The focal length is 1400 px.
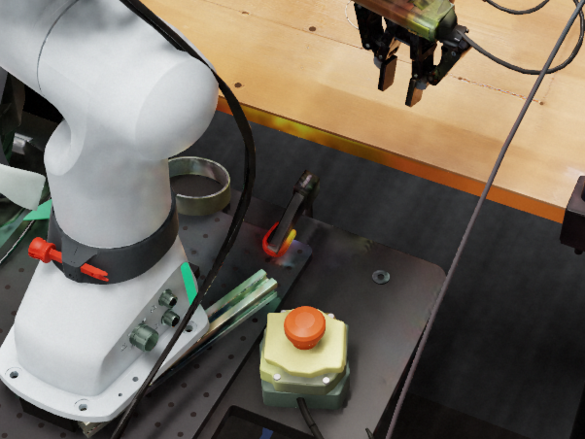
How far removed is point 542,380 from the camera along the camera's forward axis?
7.904 feet

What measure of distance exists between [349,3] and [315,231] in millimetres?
361

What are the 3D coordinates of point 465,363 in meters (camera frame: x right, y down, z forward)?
(0.303, 0.252, 2.433)

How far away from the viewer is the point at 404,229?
263.0 cm

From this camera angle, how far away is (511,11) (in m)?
1.356

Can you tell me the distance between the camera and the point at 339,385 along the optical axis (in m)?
1.374

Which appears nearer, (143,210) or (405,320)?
(143,210)

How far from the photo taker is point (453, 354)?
244.7cm

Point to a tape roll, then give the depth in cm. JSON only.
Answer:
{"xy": [199, 207], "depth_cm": 152.4}

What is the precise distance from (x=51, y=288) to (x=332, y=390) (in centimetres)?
29.0

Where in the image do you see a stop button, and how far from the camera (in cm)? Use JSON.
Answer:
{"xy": [294, 340], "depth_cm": 134.3}

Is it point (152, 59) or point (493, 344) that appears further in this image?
point (493, 344)

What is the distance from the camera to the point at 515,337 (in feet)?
8.095

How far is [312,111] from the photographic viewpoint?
1634mm

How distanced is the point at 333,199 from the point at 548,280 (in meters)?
0.437

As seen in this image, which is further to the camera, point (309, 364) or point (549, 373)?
point (549, 373)

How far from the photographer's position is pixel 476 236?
2616mm

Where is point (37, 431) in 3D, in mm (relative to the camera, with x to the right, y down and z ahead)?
(-249, 207, 1364)

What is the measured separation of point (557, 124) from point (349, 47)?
0.273m
